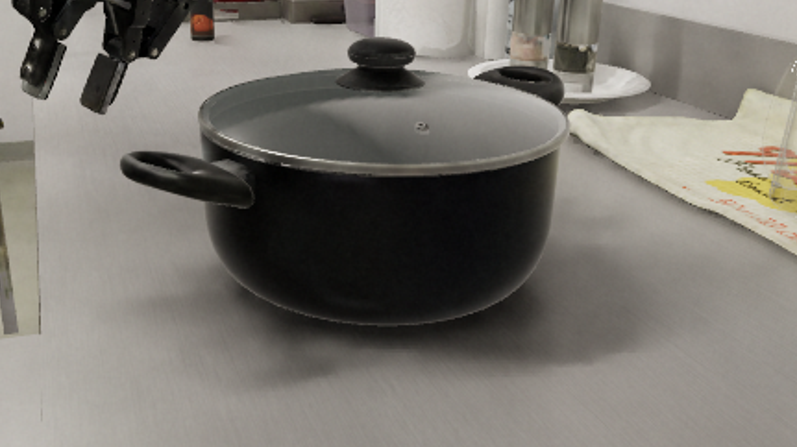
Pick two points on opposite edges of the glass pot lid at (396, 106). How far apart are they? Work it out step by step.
True span: about 24.1 cm
Endpoints: (199, 106), (556, 106)
Span in the image = 556 - 199 = 357 px
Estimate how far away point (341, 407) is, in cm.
44.4
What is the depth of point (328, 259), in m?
0.491
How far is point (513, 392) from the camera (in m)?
0.458
